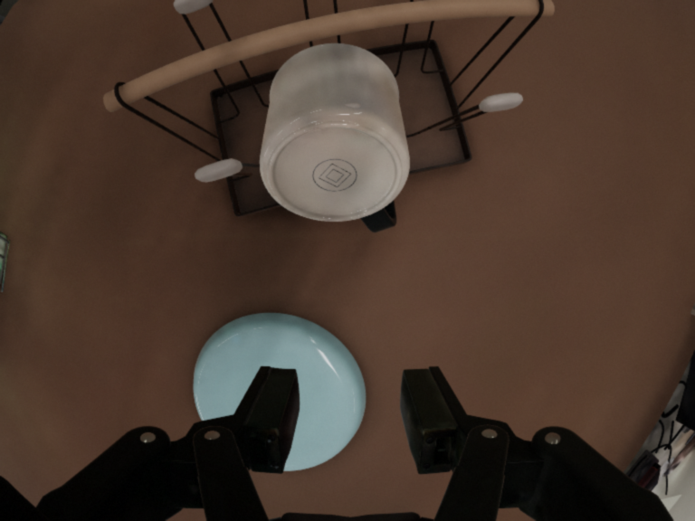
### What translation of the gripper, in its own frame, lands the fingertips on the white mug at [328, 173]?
Left 0.012 m / up 0.096 m / forward 0.053 m.

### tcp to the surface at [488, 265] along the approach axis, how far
0.193 m.

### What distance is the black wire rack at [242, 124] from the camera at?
0.322 m.

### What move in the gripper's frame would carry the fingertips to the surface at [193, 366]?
Left 0.164 m / down 0.081 m / forward 0.188 m.

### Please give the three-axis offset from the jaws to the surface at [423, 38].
Right 0.077 m / up 0.260 m / forward 0.197 m.

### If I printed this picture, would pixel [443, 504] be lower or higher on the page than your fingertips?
Lower.

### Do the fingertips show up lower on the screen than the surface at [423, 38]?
Yes.

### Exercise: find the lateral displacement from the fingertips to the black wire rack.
Left 0.102 m.

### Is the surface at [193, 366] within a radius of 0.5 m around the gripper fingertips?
Yes.

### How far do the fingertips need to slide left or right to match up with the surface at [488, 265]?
Right 0.139 m.

